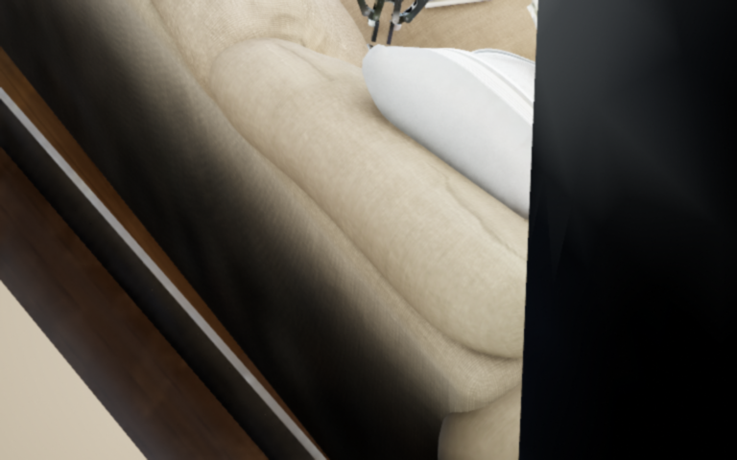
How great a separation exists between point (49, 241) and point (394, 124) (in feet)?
3.923

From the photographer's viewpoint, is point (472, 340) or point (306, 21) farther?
point (306, 21)

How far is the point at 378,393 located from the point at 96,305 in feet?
2.926

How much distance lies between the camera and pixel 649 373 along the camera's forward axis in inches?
97.26

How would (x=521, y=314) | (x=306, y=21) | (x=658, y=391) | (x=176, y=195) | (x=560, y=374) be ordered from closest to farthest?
(x=658, y=391), (x=560, y=374), (x=521, y=314), (x=306, y=21), (x=176, y=195)

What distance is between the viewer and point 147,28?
4.064 metres

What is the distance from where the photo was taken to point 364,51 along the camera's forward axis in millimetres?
4167

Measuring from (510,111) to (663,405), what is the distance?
1.257 metres

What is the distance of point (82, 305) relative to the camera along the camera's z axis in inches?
181.42

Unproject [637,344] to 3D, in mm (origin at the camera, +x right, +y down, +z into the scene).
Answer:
(265, 113, 2463)

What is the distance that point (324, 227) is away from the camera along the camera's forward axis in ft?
12.348

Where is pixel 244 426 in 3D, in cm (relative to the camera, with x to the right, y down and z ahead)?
(-21.9, 34.7, 440.5)

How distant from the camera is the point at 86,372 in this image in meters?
4.509

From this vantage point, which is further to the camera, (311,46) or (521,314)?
(311,46)

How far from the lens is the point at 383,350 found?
3.780 m

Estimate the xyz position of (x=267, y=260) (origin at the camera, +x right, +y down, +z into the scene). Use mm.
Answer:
(-165, 49, 4070)

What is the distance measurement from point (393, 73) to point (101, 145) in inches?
42.44

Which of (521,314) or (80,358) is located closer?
(521,314)

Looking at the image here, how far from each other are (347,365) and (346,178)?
0.414 meters

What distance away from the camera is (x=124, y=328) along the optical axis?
4.571 metres

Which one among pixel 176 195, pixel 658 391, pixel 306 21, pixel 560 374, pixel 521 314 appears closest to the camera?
pixel 658 391

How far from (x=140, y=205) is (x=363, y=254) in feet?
3.142

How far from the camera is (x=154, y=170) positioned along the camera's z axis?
4.387 metres
